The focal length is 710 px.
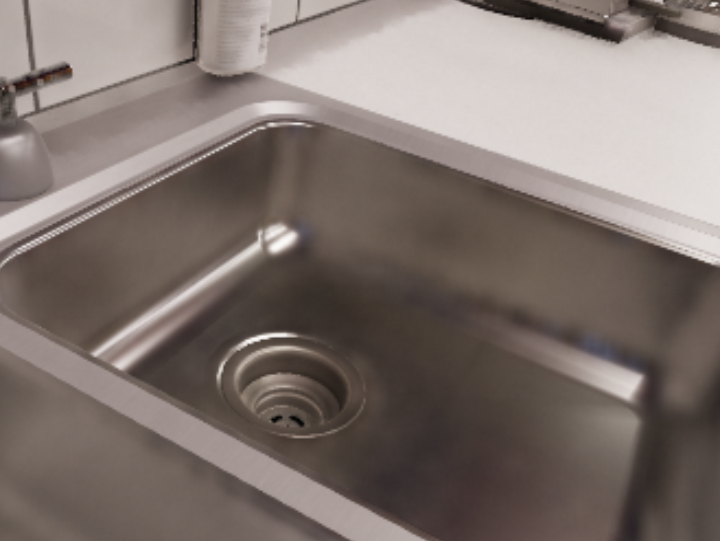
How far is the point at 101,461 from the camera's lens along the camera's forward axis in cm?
32.1

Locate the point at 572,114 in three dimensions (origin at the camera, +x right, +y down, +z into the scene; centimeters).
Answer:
(21.7, -15.8, 75.8)

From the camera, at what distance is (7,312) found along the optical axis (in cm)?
35.5

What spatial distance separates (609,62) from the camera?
0.960 meters

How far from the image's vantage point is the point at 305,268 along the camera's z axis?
0.659 metres

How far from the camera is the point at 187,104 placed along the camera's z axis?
0.599m

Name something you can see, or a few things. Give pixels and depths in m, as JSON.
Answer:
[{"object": "drip tray", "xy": [716, 20], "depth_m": 1.102}, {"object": "faucet handle", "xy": [5, 93], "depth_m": 0.409}]

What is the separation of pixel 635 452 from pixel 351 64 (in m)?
0.486

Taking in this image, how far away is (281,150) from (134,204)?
18.5cm

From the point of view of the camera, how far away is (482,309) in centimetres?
62.6

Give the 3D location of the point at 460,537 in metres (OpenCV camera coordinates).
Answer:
(0.063, 0.168, 0.437)

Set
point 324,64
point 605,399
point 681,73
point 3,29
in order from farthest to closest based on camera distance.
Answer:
point 681,73 > point 324,64 > point 605,399 > point 3,29

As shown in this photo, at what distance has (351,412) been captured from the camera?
0.521 meters

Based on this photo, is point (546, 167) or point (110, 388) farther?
point (546, 167)

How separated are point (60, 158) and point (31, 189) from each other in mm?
59

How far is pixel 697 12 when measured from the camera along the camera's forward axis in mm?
1112

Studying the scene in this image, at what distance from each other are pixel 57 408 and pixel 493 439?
0.315 m

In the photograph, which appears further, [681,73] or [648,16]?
[648,16]
